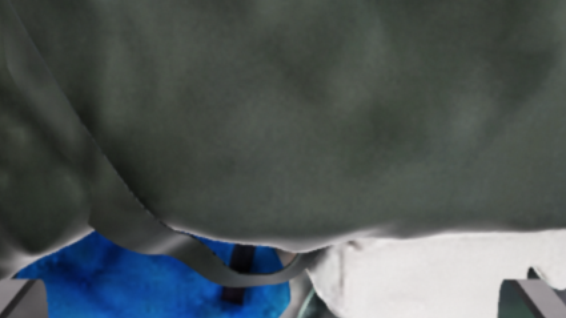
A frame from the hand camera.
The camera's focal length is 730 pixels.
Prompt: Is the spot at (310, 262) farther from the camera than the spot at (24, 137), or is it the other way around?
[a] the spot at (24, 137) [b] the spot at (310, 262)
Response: [b]

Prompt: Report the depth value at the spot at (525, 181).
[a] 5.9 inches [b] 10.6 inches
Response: [b]

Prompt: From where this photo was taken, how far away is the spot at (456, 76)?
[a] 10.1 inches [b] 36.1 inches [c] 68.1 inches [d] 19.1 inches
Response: [a]

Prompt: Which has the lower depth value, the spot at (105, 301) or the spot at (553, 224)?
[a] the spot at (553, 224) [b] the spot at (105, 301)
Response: [a]

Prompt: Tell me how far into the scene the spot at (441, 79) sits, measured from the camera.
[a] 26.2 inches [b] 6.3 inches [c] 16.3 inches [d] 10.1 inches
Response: [d]

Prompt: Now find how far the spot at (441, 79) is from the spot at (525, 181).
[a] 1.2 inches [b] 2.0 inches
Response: [b]

